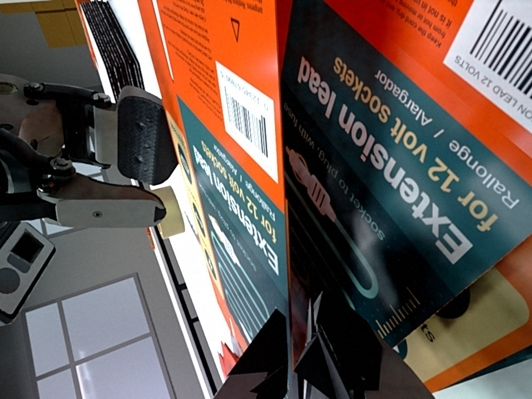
How far does the TCP still need to travel forward to reach the level of the point at column 107, row 113, in cm? About 12.9 centimeters
How far sideways must you move the gripper to be aligned with the point at column 393, row 201, in cm? 2.9 centimeters right
Ignoring left-right and up-down, how far ahead of the fingers along the approach axis is the point at column 393, row 201, in cm? About 1.1 centimeters
Must the jaws be moved left so they line up with the point at column 107, row 113? Yes
